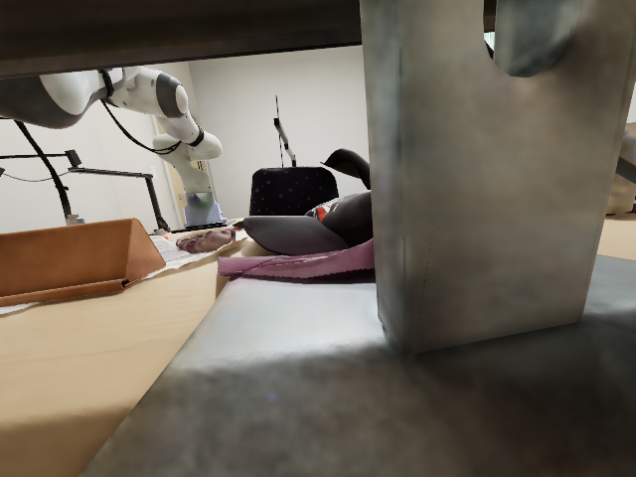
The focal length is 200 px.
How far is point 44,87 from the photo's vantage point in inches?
8.57

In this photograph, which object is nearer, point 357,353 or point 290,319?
point 357,353

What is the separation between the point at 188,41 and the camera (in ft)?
0.384

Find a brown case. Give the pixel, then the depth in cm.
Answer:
(53, 275), 18.5 cm

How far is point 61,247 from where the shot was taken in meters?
0.193

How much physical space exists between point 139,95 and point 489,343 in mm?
787

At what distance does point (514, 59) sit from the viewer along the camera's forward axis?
2.54 inches

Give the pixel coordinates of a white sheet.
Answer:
[175, 263]

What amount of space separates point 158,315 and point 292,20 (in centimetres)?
20.5

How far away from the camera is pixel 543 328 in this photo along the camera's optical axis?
72 millimetres

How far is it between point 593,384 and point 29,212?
169.9cm

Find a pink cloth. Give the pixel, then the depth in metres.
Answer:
(359, 257), 0.136 metres

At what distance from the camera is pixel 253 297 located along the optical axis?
123 mm

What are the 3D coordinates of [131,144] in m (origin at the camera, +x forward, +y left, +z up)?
(1.578, 1.495, 0.754)

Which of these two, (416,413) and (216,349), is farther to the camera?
(216,349)

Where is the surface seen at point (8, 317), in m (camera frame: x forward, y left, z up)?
(0.157, 0.247, -0.063)

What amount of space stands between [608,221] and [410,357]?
35.6 cm

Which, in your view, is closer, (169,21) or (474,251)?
(474,251)

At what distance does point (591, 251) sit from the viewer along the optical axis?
2.62 inches

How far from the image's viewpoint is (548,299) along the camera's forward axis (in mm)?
69

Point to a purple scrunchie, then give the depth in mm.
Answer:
[211,244], 304 mm
